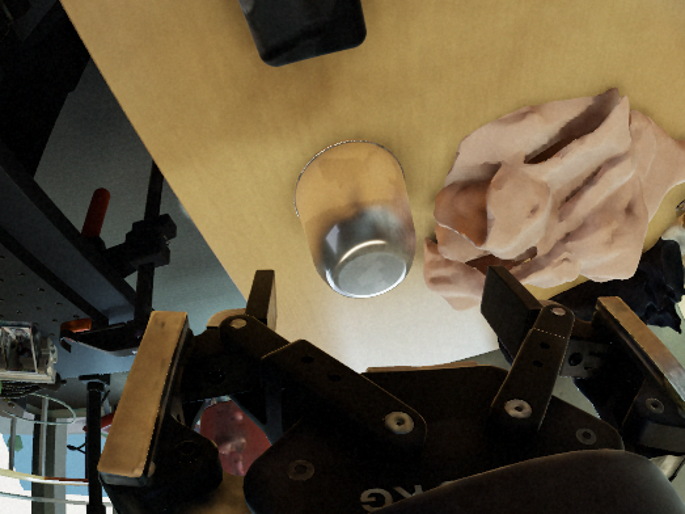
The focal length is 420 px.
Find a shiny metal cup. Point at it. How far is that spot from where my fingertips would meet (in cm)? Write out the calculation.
Where the fingertips would meet: pixel (379, 276), depth ≈ 17.3 cm
Shiny metal cup: pixel (362, 184), depth ≈ 21.7 cm
Ahead = object depth - fingertip depth = 21.7 - 17.3 = 4.4 cm
Right of the fingertips ≈ 0.0 cm
Down from the fingertips ≈ -4.6 cm
Straight-line distance = √(ahead² + right² + down²) = √(4.4² + 0.0² + (-4.6)²) = 6.4 cm
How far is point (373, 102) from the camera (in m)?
0.21
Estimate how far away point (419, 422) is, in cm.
7.2
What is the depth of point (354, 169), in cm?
22.1
